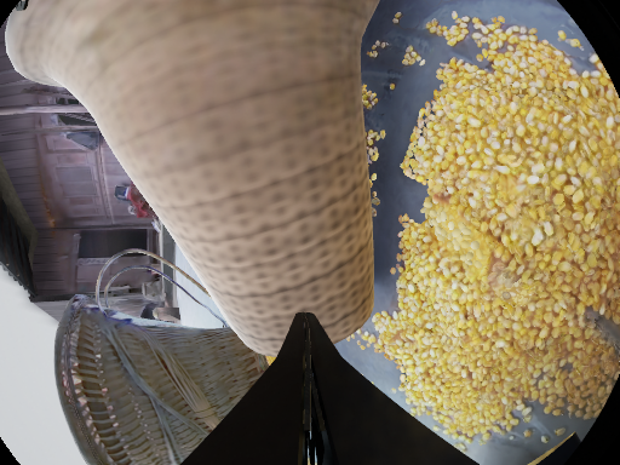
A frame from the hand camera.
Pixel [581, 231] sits 13 cm from the camera.
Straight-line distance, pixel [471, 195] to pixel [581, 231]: 12 cm.
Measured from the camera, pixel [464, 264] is 25 cm away.
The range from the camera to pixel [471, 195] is 22 cm.
